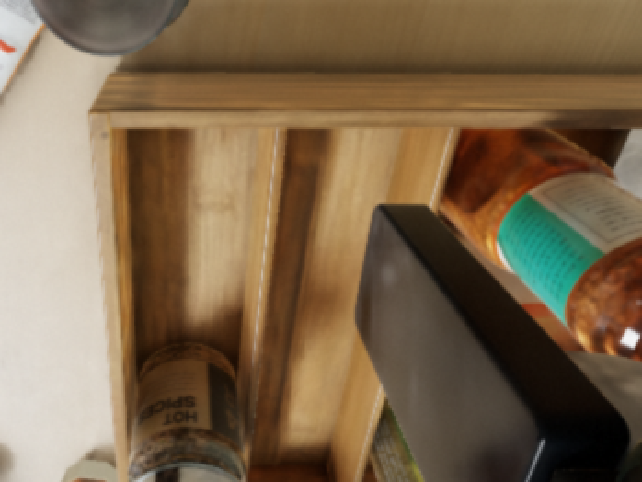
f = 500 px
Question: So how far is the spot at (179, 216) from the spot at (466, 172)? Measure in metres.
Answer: approx 0.125 metres

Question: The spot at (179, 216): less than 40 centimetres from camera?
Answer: Yep

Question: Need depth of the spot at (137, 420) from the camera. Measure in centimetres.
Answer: About 24.7 centimetres from the camera.

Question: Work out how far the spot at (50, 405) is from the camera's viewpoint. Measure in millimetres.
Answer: I'd estimate 297 millimetres.

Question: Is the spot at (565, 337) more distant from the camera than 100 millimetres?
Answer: Yep

